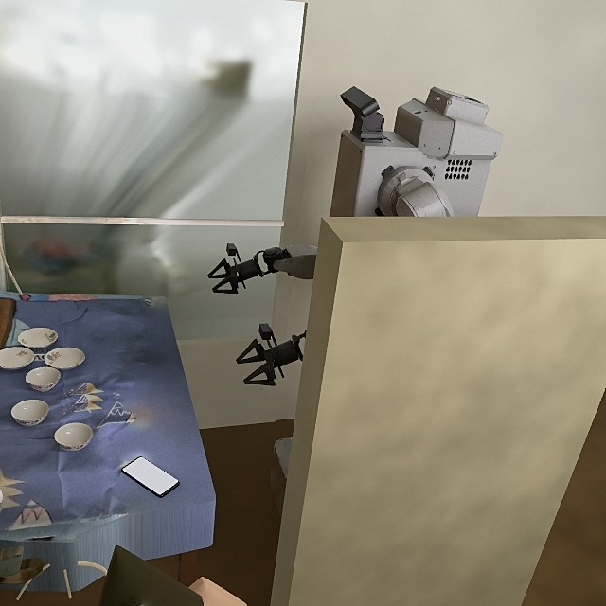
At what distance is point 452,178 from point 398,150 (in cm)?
18.8

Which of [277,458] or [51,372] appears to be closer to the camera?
[51,372]

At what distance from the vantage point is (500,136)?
5.847 feet

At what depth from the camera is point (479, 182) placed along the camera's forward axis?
1.876 metres

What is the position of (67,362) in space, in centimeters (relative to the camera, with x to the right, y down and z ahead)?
(-69.5, 17.5, 199.8)

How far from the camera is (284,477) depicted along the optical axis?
240.7 cm

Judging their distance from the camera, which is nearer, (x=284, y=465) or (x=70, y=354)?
(x=70, y=354)

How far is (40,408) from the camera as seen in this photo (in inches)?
69.83

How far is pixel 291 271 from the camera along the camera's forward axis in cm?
217.7

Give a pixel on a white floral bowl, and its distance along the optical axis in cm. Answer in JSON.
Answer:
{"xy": [29, 415], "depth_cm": 176.4}

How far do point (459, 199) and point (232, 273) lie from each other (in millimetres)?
728

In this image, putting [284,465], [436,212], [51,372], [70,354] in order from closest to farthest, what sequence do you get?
[436,212] → [51,372] → [70,354] → [284,465]

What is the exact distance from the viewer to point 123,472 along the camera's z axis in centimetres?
162.0

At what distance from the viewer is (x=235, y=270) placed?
2.142 m

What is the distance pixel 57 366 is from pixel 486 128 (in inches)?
54.05

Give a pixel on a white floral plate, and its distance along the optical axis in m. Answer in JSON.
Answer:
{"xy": [69, 355], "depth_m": 2.027}

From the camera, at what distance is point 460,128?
5.678ft

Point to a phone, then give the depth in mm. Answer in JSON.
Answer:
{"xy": [151, 481], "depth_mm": 1601}

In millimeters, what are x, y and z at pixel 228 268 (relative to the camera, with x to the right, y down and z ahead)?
(-244, -113, 2218)

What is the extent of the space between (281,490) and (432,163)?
4.285 ft
